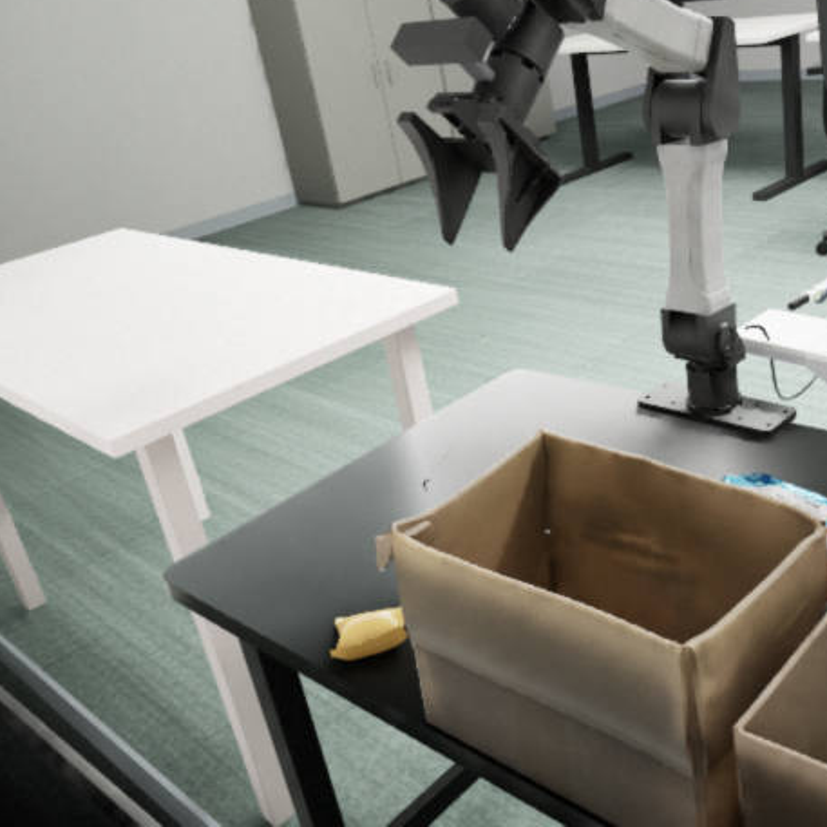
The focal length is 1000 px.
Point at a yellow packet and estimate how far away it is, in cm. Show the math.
Position in the image: (373, 641)
Opposite edges: (338, 640), (403, 627)
Apparent size = √((403 − 338)² + (640 − 627)²) = 66 px
True size ≈ 6.1 cm
Distance from the camera = focal length × true size ÷ apparent size = 1000 × 6.1 ÷ 66 = 92.4 cm
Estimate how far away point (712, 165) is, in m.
1.12
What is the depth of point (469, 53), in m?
0.81
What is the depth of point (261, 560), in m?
1.10
